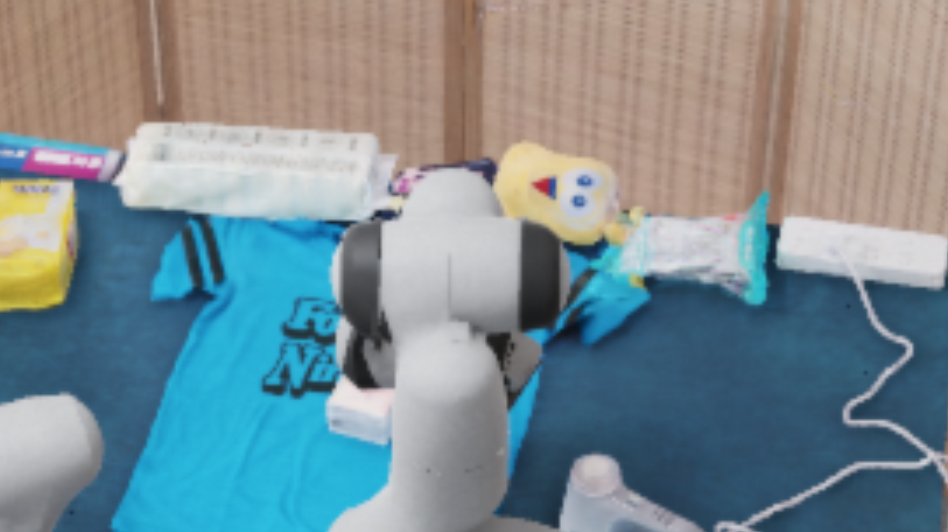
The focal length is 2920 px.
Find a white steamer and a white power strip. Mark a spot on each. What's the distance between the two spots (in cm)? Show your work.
White steamer: pixel (599, 523), depth ≈ 328.4 cm
White power strip: pixel (795, 232), depth ≈ 364.2 cm
Offset across the image ≈ 43.5 cm
Depth offset = 364.2 − 328.4 = 35.8 cm
Distance = √(offset across the image² + depth offset²) = √(43.5² + 35.8²) = 56.3 cm
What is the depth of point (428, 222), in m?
2.680
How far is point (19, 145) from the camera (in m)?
3.760
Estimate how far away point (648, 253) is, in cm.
361.7
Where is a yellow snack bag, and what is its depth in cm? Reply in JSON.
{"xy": [29, 211], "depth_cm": 362.8}
